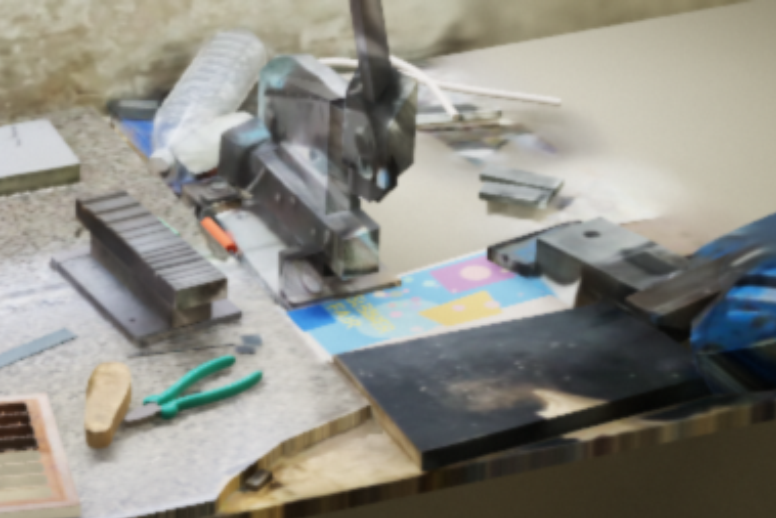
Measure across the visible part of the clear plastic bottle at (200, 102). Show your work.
Real size ≈ 6.7 cm
Endpoints: (176, 85), (219, 116)
Apparent size = √((219 − 176)² + (116 − 85)²) = 53 px
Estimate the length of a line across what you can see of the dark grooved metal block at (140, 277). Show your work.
Real size ≈ 12.4 cm
Endpoints: (104, 316), (180, 236)
Apparent size = √((180 − 104)² + (316 − 236)²) = 110 px
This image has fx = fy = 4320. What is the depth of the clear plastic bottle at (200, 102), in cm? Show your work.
Depth = focal length × real size ÷ apparent size = 4320 × 6.7 ÷ 53 = 546.1 cm
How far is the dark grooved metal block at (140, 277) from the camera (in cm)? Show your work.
Depth = focal length × real size ÷ apparent size = 4320 × 12.4 ÷ 110 = 487.0 cm
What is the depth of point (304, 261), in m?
4.813
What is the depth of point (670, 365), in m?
4.660
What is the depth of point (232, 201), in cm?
500.7
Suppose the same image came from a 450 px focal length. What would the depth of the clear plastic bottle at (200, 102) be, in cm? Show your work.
Depth = focal length × real size ÷ apparent size = 450 × 6.7 ÷ 53 = 56.9 cm
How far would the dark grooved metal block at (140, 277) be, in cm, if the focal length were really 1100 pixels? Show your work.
Depth = focal length × real size ÷ apparent size = 1100 × 12.4 ÷ 110 = 124.0 cm
